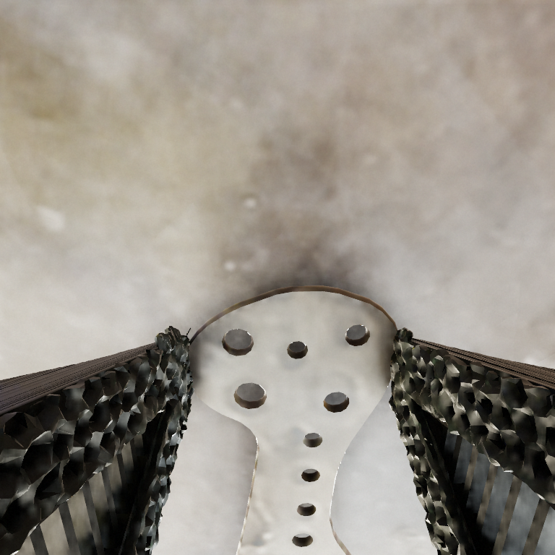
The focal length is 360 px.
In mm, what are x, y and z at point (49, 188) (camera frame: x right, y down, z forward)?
(-60, -23, 95)

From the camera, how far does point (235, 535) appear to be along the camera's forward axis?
0.510 ft

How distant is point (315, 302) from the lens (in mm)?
87

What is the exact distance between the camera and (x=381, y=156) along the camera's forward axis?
9.1cm

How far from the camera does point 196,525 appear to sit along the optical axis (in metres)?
0.153

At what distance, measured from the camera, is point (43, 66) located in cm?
8.3

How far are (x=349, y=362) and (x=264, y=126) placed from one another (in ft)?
0.206

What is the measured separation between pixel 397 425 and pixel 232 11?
10.2 cm

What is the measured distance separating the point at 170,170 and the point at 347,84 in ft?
0.157

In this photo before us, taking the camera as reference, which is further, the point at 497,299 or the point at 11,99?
the point at 497,299

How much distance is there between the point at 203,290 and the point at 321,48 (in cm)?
6.9

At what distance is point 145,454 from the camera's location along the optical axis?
74 millimetres

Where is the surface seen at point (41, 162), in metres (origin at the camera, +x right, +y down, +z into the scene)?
(-0.060, -0.029, 0.092)

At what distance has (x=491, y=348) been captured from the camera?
0.377 ft

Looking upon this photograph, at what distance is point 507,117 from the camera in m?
0.087

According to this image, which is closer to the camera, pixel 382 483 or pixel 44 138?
pixel 44 138
